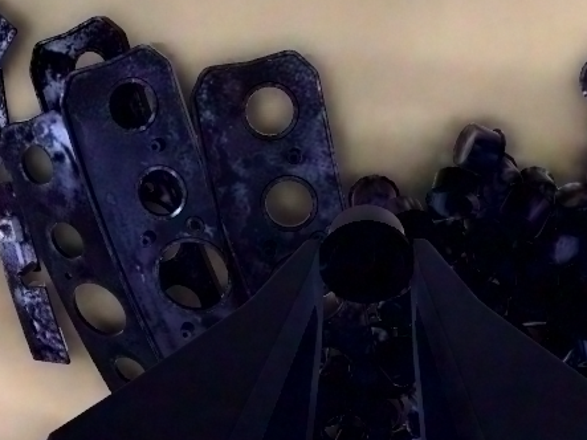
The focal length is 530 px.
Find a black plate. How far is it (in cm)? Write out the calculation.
Location: (286, 157)
Edge pixels: (208, 190), (336, 163)
Size in pixels = sqrt((336 - 208)^2 + (190 - 163)^2) = 131 px
Actual size ≈ 5.0 cm
Distance = focal length * actual size / size in pixels = 530 * 5.0 / 131 = 20.2 cm
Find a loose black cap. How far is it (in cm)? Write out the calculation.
Location: (355, 268)
Edge pixels: (367, 204), (367, 303)
Size in pixels = 303 - 204 = 99 px
Actual size ≈ 2.2 cm
Distance = focal length * actual size / size in pixels = 530 * 2.2 / 99 = 11.8 cm
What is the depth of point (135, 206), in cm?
19.6
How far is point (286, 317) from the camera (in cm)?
7.4
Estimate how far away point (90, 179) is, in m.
0.192
